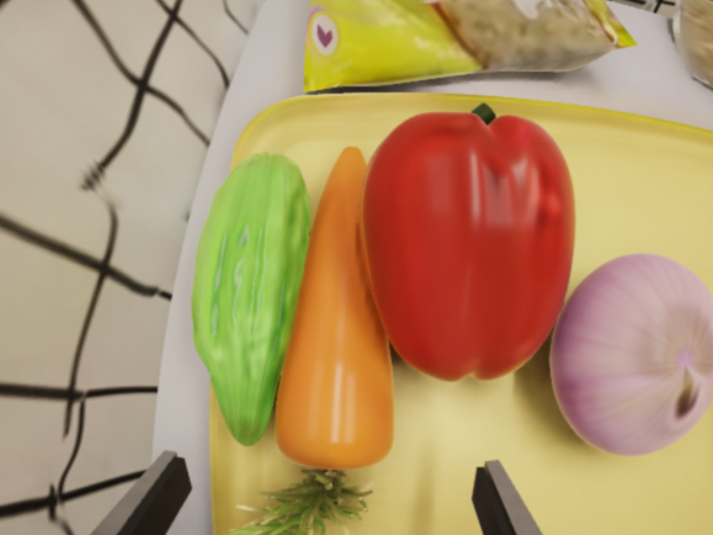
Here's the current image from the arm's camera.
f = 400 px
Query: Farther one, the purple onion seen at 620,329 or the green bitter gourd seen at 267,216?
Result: green bitter gourd
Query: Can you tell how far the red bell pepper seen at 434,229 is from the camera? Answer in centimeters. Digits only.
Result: 11.0
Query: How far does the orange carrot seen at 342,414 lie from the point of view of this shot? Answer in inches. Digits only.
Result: 5.1
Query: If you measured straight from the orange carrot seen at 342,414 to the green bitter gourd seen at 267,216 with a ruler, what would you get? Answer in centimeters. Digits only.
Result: 7.9
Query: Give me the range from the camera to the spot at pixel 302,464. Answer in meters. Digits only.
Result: 0.132
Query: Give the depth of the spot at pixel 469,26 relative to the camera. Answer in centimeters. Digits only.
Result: 18.6
